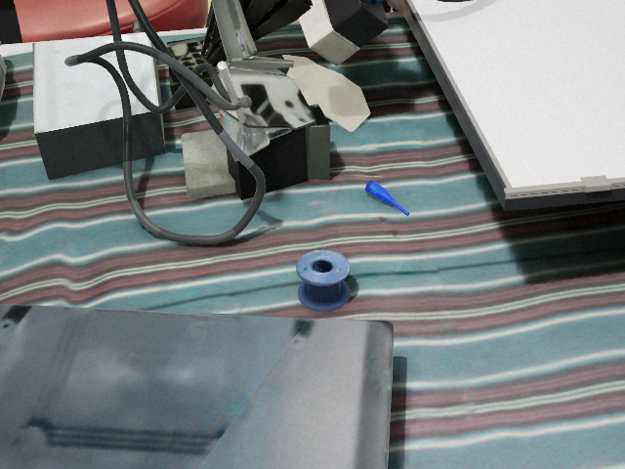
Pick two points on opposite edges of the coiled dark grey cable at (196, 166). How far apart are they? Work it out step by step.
True span ≈ 12.7 cm
Edge pixels: (140, 43), (229, 239)
Apparent span = √((229 − 140)² + (239 − 43)²) = 215 px
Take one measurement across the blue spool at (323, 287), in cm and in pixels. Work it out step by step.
True span ≈ 3.5 cm
Edge pixels: (323, 250), (323, 311)
Apparent span = 311 − 250 = 61 px
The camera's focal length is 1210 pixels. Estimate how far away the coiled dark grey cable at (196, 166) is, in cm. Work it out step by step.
Depth = focal length × true span / apparent span = 1210 × 12.7 / 215 = 71.5 cm
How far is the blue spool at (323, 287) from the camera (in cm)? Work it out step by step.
Depth = focal length × true span / apparent span = 1210 × 3.5 / 61 = 69.4 cm
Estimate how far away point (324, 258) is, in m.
0.68
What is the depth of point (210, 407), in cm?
57.5
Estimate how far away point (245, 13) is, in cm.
80.4
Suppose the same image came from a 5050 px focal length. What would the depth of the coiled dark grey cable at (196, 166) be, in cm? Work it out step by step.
Depth = focal length × true span / apparent span = 5050 × 12.7 / 215 = 298.3 cm
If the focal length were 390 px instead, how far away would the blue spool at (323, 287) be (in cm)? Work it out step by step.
Depth = focal length × true span / apparent span = 390 × 3.5 / 61 = 22.4 cm
